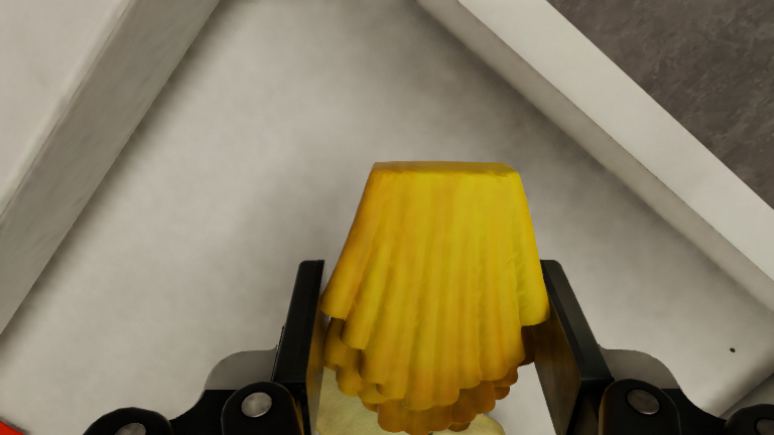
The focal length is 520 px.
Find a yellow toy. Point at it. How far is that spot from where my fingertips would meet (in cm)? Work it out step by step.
Where the fingertips would meet: pixel (427, 282), depth ≈ 13.4 cm
Yellow toy: pixel (452, 237), depth ≈ 11.0 cm
Ahead = object depth − fingertip depth = 11.0 − 13.4 = -2.4 cm
Right of the fingertips ≈ 0.3 cm
Down from the fingertips ≈ -1.3 cm
Total distance = √(ahead² + right² + down²) = √((-2.4)² + 0.3² + (-1.3)²) = 2.7 cm
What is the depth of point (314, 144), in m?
0.229
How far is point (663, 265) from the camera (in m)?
0.240
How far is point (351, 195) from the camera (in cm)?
23.6
